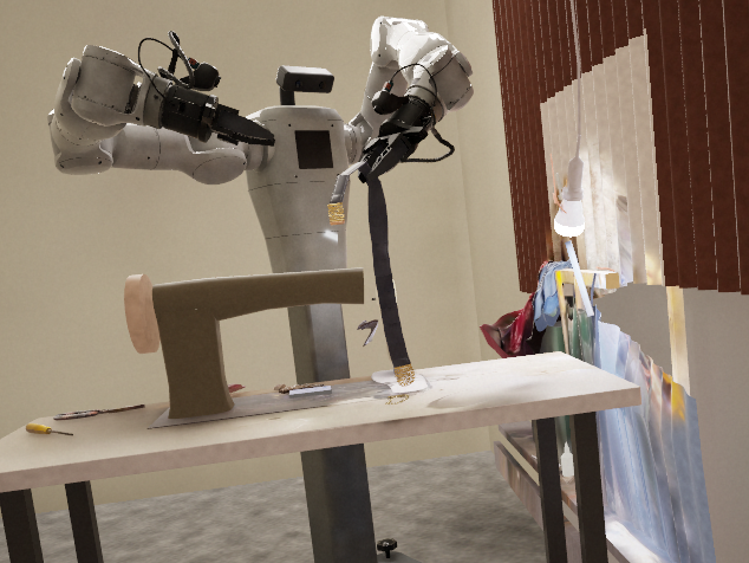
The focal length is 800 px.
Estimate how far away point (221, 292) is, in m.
1.491
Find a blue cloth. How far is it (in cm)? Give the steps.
Position in the image: (542, 295)
Edges: (539, 331), (558, 261)
Apparent size = √((558 - 539)² + (331 - 261)²) = 73 px
True size ≈ 18.2 cm
Depth = focal length · true size / apparent size = 800 · 18.2 / 73 = 199.5 cm
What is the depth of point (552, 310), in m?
1.952
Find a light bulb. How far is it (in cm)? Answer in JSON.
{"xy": [574, 173], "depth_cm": 157.8}
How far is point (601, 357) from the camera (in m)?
1.645
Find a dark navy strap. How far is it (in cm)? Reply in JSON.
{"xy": [377, 214], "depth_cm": 136.8}
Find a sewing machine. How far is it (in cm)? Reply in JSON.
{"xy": [199, 393], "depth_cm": 149.9}
